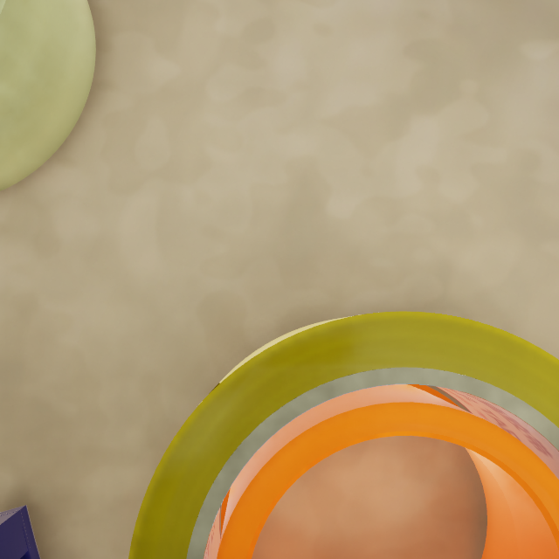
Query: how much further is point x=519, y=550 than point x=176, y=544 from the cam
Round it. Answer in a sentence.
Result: The range offset of point x=519, y=550 beyond point x=176, y=544 is 2 centimetres.
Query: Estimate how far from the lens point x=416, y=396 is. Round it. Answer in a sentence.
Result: Looking through the camera, point x=416, y=396 is about 12 centimetres away.
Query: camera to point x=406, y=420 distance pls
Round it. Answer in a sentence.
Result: From where the picture was taken, point x=406, y=420 is about 11 centimetres away.
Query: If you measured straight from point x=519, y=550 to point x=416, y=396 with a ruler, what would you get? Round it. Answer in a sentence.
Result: The distance from point x=519, y=550 to point x=416, y=396 is 4 centimetres.
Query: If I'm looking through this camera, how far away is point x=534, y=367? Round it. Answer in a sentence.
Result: The distance between the lens and point x=534, y=367 is 11 centimetres.
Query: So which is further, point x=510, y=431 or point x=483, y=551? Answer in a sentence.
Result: As for point x=510, y=431 and point x=483, y=551, the farther away is point x=483, y=551.
